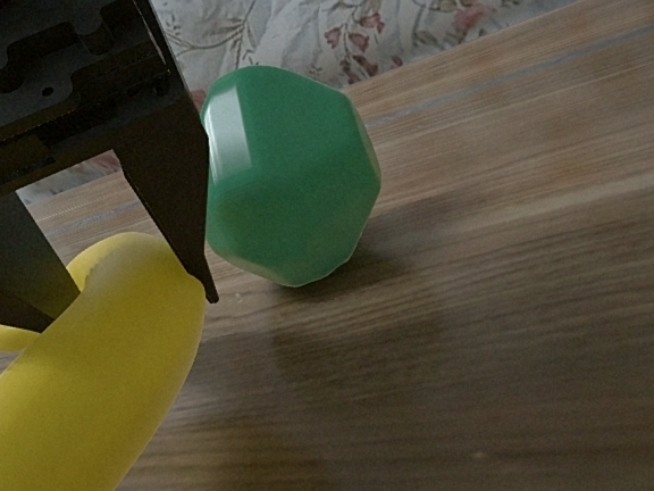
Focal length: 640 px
Where along the depth axis is the green faceted block at [302, 176], counting from the camera, in mm?
Answer: 244 mm
Is the point at [351, 55] more distant from the camera than 500 mm? (Y/N)
Answer: Y
Let me know the depth of the point at [341, 152]. [mm]
Answer: 254 mm
which is nearer, the point at [105, 309] or the point at [262, 265]
Answer: the point at [105, 309]
Could you figure out which of the point at [159, 240] and the point at [337, 93] is farther away?
Answer: the point at [337, 93]
